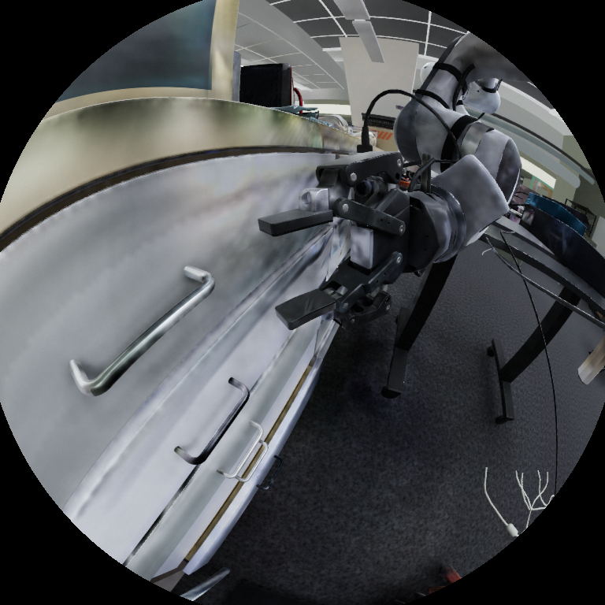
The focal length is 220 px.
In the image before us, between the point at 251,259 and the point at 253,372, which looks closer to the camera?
the point at 251,259

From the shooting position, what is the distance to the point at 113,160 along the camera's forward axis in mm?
61

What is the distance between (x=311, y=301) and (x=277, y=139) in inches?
6.25

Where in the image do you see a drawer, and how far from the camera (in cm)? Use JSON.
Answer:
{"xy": [193, 488], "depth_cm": 19.3}

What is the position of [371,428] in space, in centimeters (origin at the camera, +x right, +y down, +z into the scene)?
(26.8, 48.9, 72.9)

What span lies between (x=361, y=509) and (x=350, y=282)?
0.799 meters

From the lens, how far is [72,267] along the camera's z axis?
0.062 m

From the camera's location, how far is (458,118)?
0.466ft

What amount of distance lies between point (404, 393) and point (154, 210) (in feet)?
3.358

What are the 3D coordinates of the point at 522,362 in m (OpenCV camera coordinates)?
(1.025, 0.281, 0.624)

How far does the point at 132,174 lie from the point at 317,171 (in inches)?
26.96

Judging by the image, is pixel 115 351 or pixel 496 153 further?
pixel 496 153

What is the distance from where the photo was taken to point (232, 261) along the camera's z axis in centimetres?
19.0

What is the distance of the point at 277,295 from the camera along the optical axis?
11.10 inches

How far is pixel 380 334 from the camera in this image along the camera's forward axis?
3.641ft

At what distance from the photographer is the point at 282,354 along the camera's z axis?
36.8cm

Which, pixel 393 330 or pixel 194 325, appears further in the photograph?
pixel 393 330

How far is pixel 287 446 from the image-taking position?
674 millimetres
